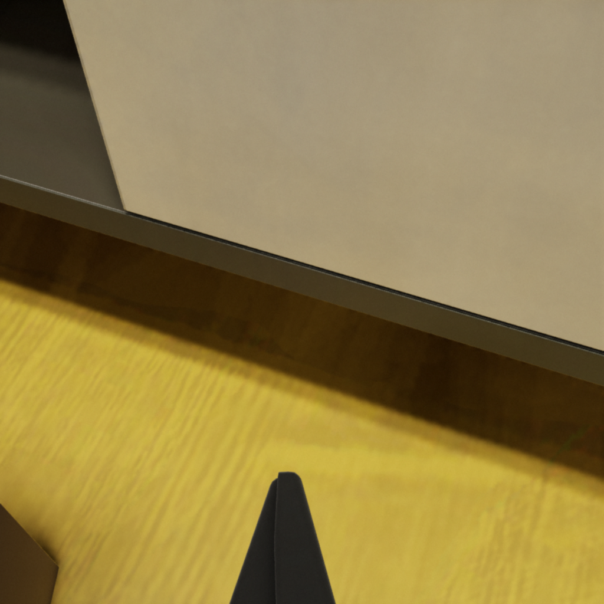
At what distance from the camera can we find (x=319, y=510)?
33.5 centimetres

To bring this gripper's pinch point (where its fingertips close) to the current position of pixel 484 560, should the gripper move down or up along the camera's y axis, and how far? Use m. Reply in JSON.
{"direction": "down", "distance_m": 0.081}

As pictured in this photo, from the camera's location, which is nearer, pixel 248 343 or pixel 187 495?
pixel 187 495

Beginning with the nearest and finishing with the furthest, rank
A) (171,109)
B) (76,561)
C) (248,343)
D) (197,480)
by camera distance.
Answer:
(171,109) → (76,561) → (197,480) → (248,343)

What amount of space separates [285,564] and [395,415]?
0.272 m

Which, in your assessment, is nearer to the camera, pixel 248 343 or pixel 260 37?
pixel 260 37

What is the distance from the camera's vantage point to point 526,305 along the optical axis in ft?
0.729

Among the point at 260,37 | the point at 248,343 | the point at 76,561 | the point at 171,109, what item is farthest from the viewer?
the point at 248,343

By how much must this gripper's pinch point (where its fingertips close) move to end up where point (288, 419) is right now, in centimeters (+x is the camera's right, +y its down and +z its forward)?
(-0.4, 2.6, 23.9)

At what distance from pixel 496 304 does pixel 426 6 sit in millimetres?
100

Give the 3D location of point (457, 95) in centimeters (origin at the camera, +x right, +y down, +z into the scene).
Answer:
(3.7, -5.0, 17.4)

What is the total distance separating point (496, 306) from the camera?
0.228 metres

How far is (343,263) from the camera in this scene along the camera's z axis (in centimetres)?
23.9

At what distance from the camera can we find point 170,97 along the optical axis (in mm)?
210

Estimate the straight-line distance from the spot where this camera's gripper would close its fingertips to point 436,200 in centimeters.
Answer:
10.8

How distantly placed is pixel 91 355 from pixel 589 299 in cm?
26.4

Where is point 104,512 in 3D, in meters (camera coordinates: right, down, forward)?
(-0.091, 0.097, 0.335)

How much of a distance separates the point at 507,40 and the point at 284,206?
0.296 feet

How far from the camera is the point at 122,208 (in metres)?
0.266

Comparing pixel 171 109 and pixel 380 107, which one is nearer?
pixel 380 107

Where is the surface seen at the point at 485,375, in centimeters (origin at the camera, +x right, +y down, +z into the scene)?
(9.5, 3.8, 37.7)

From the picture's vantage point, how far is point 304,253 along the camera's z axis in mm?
243

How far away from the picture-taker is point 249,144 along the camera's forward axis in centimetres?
21.3

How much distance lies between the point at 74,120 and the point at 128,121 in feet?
0.273

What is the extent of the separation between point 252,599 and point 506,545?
0.854 ft

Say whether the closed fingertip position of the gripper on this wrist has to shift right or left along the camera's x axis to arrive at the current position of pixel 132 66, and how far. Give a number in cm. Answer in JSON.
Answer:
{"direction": "left", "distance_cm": 4.5}

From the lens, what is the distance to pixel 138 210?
0.852 feet
